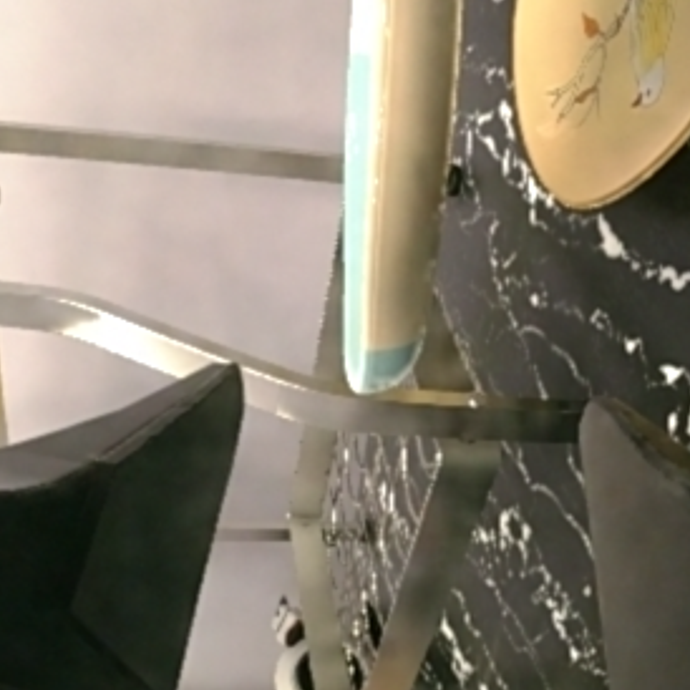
A string stretched from pixel <613, 333> to pixel <358, 69> would measure 165 millimetres.
A string stretched from pixel <258, 117> to pixel <593, 285> would measure 388 millimetres.
A string stretched from pixel <482, 127> to pixel <64, 13> would measure 358 millimetres.
